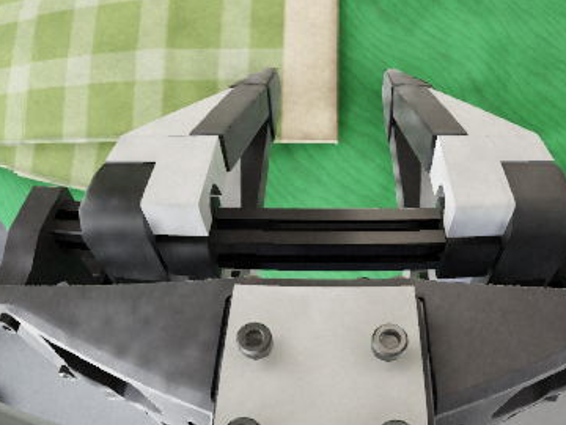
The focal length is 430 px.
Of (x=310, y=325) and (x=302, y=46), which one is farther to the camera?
(x=302, y=46)

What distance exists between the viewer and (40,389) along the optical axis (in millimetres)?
309

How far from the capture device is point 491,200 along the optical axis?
7.2cm

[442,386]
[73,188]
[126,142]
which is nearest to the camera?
[442,386]

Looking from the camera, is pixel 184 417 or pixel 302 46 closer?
pixel 184 417

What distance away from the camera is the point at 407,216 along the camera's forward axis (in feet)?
0.288

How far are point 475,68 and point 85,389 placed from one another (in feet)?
1.133

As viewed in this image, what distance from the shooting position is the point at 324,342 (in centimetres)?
5.2

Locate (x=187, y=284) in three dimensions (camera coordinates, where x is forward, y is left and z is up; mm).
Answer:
(67, 15, -11)

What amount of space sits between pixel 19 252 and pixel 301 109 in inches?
5.15

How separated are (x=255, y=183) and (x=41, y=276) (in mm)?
68

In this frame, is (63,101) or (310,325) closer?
(310,325)

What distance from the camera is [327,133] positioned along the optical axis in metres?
0.185

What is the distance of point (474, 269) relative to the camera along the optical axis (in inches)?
3.39

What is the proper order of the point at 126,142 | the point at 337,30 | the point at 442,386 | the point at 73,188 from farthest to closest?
the point at 73,188 > the point at 337,30 > the point at 126,142 > the point at 442,386

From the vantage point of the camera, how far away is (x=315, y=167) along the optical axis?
192 mm

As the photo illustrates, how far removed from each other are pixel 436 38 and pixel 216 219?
14.7 centimetres

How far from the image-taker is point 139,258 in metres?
0.090

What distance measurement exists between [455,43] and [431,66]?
17mm

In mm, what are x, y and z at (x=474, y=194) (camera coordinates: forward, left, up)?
(74, -35, 3)

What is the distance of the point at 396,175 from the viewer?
0.134m

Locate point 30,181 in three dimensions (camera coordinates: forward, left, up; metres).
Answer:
(0.211, 0.139, 0.012)

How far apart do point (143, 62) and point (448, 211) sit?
0.522 ft
